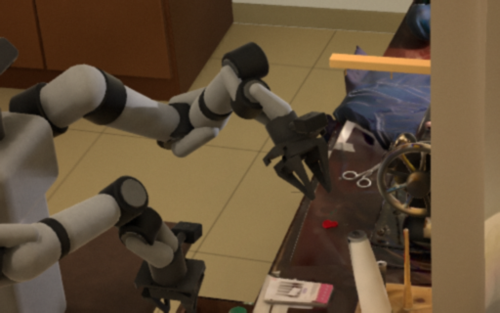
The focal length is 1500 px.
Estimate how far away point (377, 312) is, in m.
2.317
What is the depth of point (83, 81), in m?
2.517
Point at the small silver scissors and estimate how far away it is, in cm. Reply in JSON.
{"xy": [370, 172], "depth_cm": 267.5}
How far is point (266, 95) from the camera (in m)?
2.468
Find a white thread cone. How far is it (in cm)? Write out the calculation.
Location: (369, 290)
Endpoints: (354, 277), (378, 269)
Apparent span = √((378 − 354)² + (277 − 269)²) = 25 px
True span ≈ 3.9 cm
Distance from the camera = focal length × true span ÷ apparent span = 1500 × 3.9 ÷ 25 = 234.0 cm
